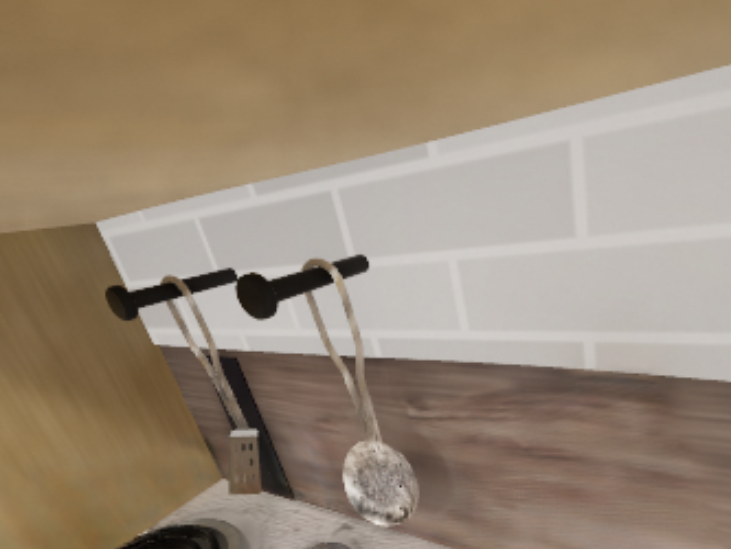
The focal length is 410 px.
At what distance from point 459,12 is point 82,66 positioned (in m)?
0.047

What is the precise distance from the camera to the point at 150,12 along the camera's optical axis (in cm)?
5.6

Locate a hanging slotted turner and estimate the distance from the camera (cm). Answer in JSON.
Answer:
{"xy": [242, 433], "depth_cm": 27.9}

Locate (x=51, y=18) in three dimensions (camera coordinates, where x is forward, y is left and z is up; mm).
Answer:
(56, 25, 22)

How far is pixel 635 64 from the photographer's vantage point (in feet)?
0.303

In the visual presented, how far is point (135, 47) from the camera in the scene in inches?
2.52

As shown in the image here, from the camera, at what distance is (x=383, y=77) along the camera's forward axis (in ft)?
0.277

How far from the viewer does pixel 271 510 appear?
0.333 m

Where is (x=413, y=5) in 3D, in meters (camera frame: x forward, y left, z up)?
(0.057, -0.010, 0.030)

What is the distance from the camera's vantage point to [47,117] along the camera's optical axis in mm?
90

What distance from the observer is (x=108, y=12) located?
55mm

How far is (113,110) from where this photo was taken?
89mm

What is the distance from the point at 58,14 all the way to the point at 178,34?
0.034ft

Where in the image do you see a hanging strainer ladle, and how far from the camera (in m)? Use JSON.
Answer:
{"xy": [378, 517], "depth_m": 0.205}
